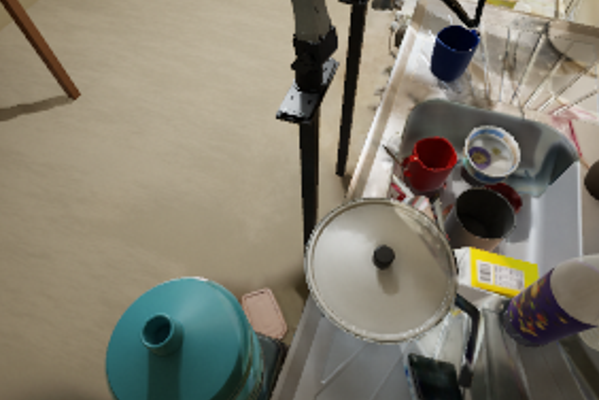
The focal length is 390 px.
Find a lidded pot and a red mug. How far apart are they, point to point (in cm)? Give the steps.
Lidded pot: at (394, 243), depth: about 50.6 cm
Red mug: at (430, 177), depth: about 85.8 cm
Difference in the image plane: about 17.4 cm
Depth difference = 85.8 - 50.6 = 35.2 cm
Total distance = sqrt(difference in the image plane^2 + depth difference^2) = sqrt(17.4^2 + 35.2^2) = 39.3 cm
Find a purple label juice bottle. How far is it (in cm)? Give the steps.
Location: (544, 303)
Edges: (562, 262), (586, 329)
Size in pixels = sqrt((586 - 562)^2 + (329 - 262)^2) = 71 px
Actual size: about 8.4 cm
Distance from the camera = focal length * actual size / size in pixels = 390 * 8.4 / 71 = 46.1 cm
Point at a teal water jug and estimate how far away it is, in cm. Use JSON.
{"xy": [158, 384], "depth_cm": 69.2}
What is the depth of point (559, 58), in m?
0.97
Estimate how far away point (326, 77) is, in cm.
89.9
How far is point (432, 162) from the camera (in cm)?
95.1
